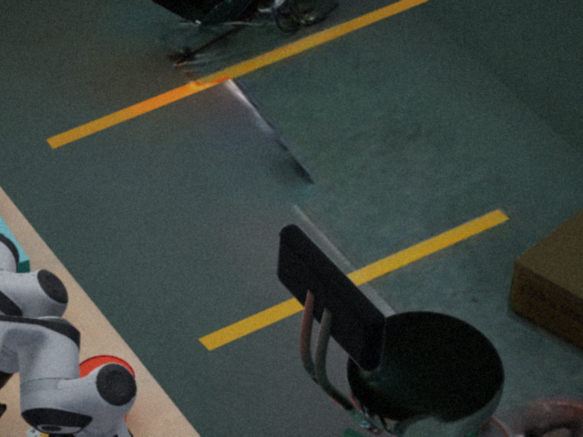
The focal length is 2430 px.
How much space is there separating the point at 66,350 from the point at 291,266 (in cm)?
74.6

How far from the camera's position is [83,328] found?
4.555 m

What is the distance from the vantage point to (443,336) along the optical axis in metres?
4.801

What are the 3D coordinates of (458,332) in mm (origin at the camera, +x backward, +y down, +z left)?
(-4810, 227, -331)

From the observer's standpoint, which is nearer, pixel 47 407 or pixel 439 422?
pixel 47 407

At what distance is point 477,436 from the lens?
5.216 meters

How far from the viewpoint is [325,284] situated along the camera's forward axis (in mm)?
4381

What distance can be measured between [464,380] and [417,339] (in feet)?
0.445

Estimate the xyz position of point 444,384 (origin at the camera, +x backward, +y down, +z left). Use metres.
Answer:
(-4.711, 0.323, -0.296)

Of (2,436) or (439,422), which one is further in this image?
(439,422)

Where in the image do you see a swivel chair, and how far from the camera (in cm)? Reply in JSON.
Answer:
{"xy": [450, 388], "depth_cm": 470.5}

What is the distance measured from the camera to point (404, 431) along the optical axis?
4.663 meters

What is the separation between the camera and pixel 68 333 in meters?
3.839

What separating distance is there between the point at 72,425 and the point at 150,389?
2.139 feet

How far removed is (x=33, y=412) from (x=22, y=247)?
94.6 centimetres

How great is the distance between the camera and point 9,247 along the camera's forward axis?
13.371ft

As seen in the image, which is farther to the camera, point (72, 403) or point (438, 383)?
point (438, 383)

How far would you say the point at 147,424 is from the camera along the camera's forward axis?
4394 mm
